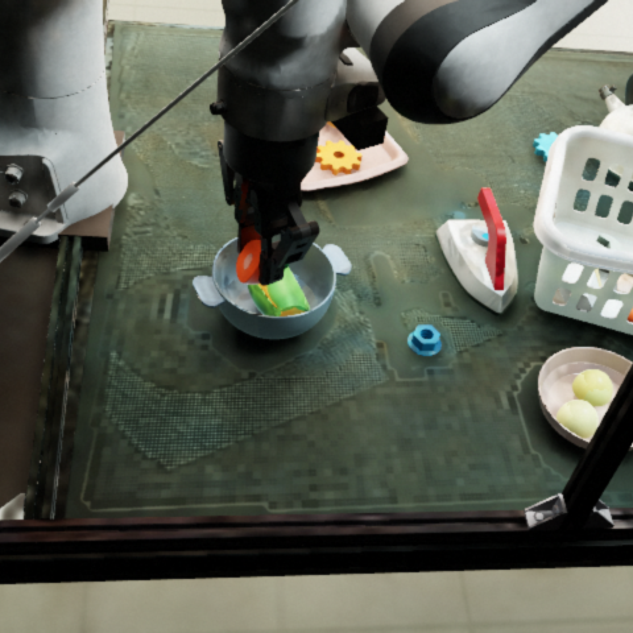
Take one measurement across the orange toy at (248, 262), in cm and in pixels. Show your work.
Real span ~ 4.0 cm
Edge pixels: (247, 284), (249, 242)
Span in the image = sqrt((249 - 247)**2 + (284 - 242)**2) = 42 px
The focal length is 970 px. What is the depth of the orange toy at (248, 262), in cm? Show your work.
Depth = focal length * real span / span in the image = 970 * 4.0 / 42 = 92.4 cm
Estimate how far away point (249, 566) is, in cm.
77.5
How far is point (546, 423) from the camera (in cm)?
89.0
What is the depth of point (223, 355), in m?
0.895
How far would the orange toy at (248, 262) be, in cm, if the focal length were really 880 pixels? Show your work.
Depth = focal length * real span / span in the image = 880 * 4.0 / 42 = 83.8 cm
